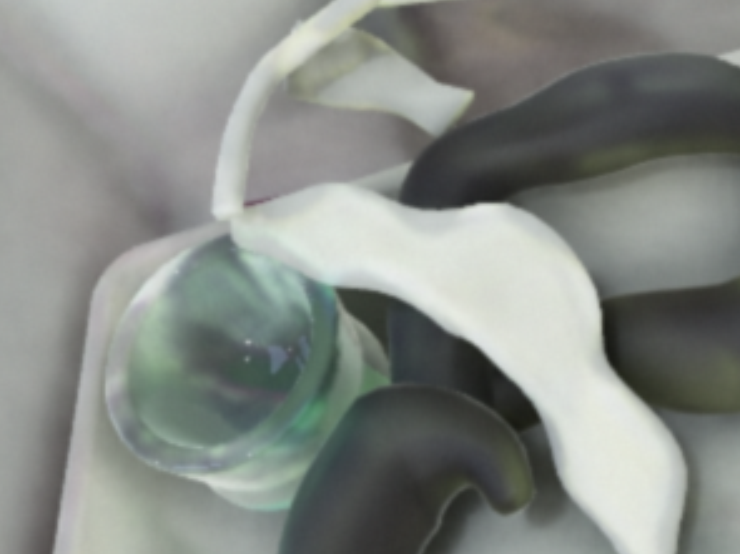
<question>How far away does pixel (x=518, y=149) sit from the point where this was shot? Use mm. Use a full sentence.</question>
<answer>In camera coordinates, pixel (x=518, y=149) has a depth of 127 millimetres.</answer>
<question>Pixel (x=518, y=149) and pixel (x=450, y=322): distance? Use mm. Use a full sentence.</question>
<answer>The actual distance between pixel (x=518, y=149) and pixel (x=450, y=322) is close to 27 millimetres.</answer>
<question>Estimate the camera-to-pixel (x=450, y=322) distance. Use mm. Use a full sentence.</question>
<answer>The depth of pixel (x=450, y=322) is 116 millimetres.</answer>
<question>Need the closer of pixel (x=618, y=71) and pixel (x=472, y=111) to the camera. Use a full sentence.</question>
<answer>Comparing pixel (x=618, y=71) and pixel (x=472, y=111), the smaller distance from the camera belongs to pixel (x=618, y=71).</answer>
